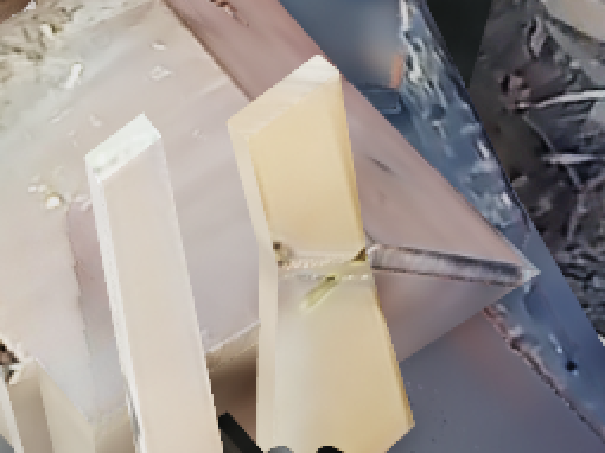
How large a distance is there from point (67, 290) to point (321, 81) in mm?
174

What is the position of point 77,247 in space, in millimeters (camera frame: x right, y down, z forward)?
(-107, 10, 690)

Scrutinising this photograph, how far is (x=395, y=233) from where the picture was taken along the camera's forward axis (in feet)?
2.42

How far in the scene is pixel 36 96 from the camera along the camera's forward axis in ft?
2.41

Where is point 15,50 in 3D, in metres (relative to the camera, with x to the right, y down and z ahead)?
(-0.148, -0.090, 0.749)

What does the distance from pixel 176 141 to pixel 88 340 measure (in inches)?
4.66

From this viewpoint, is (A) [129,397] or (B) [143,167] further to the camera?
(A) [129,397]

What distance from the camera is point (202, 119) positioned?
0.73 meters

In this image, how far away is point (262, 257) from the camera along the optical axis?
2.129 feet

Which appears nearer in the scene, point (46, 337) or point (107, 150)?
point (107, 150)

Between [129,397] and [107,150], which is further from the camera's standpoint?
[129,397]

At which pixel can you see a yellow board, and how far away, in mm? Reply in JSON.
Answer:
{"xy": [352, 392], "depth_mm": 746}

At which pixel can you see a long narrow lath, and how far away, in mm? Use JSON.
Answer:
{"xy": [157, 383], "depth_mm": 605}

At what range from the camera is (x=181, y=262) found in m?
0.57

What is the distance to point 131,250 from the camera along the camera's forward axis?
549 mm

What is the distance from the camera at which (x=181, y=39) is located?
2.496ft

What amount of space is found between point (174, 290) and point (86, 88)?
0.20 metres

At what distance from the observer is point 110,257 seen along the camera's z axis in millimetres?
552
